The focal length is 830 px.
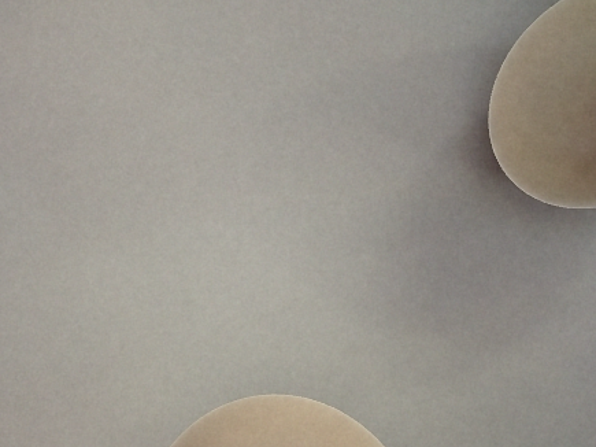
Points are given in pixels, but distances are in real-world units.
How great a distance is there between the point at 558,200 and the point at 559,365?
0.131 feet

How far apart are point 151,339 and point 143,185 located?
3.4 centimetres

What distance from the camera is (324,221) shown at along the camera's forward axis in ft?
0.603

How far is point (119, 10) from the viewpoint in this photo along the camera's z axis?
0.623ft

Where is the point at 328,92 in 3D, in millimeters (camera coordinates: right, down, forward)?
(7, -30, 188)

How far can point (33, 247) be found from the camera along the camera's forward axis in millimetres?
182

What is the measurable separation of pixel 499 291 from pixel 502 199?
0.020 m

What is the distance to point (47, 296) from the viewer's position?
18.1cm

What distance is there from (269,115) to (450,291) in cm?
5.6

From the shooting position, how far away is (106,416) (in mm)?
177

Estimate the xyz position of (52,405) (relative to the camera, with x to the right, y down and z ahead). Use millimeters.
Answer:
(-53, 39, 177)

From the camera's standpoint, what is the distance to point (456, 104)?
18.8cm

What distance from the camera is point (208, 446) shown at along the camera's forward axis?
10.3cm

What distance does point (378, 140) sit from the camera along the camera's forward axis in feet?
0.611

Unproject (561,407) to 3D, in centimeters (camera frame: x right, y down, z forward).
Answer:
(5.7, 4.0, 17.9)

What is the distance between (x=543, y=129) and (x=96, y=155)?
0.096m

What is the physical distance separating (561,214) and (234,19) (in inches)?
3.37

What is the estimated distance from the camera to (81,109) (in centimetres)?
18.7
